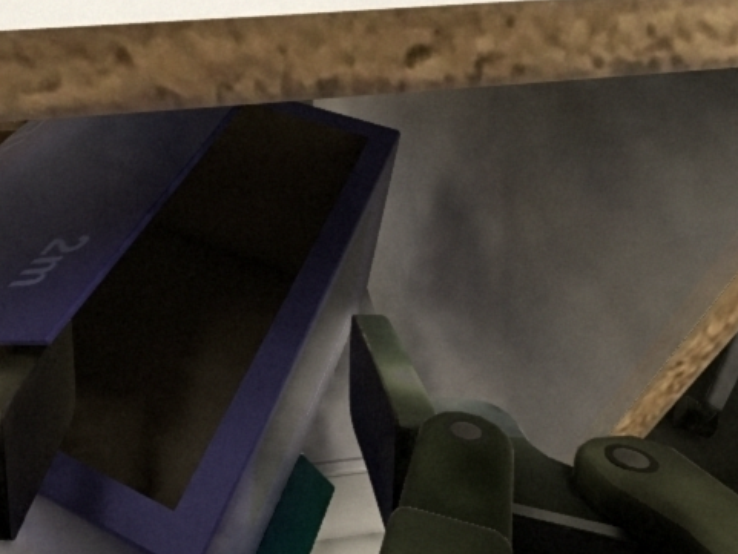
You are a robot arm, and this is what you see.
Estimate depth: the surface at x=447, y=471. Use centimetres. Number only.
8.7
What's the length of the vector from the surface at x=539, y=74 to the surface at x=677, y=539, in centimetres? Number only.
5.5
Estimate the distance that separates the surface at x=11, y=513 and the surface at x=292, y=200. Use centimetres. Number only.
21.3
